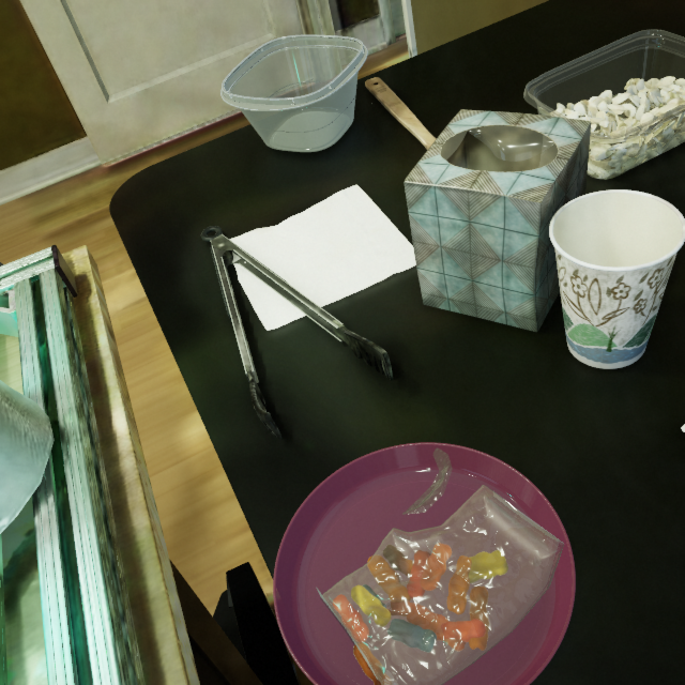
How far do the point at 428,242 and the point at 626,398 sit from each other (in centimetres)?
19.4

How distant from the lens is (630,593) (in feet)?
1.430

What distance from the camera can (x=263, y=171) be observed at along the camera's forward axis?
0.869m

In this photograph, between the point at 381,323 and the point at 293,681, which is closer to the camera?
the point at 381,323

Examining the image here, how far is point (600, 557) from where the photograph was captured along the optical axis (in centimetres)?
45.5

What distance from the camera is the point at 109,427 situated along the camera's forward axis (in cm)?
54.5

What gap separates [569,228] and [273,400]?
271 millimetres

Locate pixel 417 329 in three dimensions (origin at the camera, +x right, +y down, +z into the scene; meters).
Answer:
(0.066, -0.012, 0.630)

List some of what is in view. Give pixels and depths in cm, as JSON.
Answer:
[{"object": "clear plastic container", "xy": [315, 113], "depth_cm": 82.0}, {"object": "paper cup", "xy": [598, 269], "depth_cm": 47.4}, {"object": "clear plastic packet", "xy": [446, 612], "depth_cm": 42.6}, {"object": "brown wooden spoon", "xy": [410, 125], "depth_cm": 86.1}, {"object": "blue grey tissue box", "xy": [496, 188], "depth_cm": 52.4}]

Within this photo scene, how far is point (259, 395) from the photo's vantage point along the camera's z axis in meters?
0.594

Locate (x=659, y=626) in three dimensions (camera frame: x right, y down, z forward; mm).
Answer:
(184, 165, 419)

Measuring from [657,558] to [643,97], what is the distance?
0.515 meters

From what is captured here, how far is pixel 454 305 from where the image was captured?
0.628 m

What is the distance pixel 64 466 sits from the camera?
1.560 ft

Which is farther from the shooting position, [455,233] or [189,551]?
[189,551]

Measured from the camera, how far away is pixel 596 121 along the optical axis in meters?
0.739

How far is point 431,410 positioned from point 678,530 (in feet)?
0.622

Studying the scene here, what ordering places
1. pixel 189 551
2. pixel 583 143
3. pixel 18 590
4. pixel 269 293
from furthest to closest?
pixel 189 551, pixel 269 293, pixel 583 143, pixel 18 590
